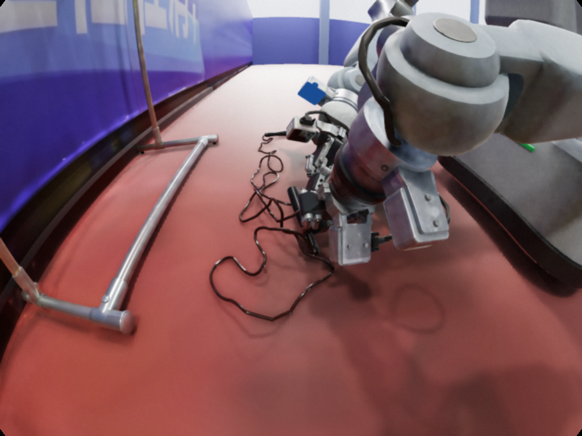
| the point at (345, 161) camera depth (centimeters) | 21.1 |
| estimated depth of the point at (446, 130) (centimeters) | 11.5 |
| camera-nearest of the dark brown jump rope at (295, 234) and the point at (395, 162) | point at (395, 162) |
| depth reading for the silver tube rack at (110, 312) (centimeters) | 24.7 |
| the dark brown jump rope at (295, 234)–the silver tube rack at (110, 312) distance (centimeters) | 28.7 |
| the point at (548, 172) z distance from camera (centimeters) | 24.3 |
